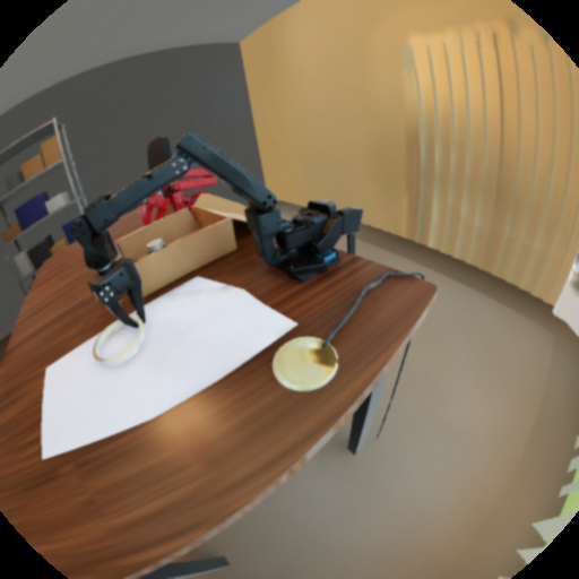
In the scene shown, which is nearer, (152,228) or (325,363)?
(325,363)

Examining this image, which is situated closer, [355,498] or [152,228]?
[152,228]

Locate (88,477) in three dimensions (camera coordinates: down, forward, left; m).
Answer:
(0.188, 0.141, 0.201)

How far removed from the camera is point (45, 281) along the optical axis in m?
0.60

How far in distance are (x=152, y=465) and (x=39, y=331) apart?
0.48 m

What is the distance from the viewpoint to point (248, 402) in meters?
0.21

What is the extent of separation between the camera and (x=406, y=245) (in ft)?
6.14

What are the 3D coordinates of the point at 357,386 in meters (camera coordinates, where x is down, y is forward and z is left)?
(0.089, 0.213, -0.063)

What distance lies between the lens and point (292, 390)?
220mm

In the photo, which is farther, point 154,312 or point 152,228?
point 152,228

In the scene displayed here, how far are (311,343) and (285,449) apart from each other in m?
0.11

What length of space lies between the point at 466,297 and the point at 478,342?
36.5 cm

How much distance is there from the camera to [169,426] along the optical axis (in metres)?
0.20

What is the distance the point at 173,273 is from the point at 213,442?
310mm

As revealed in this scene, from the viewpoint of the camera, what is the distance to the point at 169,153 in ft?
4.03

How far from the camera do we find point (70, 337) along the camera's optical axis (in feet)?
1.07

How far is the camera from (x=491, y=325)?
3.542ft

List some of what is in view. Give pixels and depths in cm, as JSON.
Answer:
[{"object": "pale yellow disc", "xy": [300, 374], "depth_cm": 22.7}, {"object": "white paper sheet", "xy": [199, 351], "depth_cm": 27.3}, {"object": "cream ring", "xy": [106, 363], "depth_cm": 25.5}]
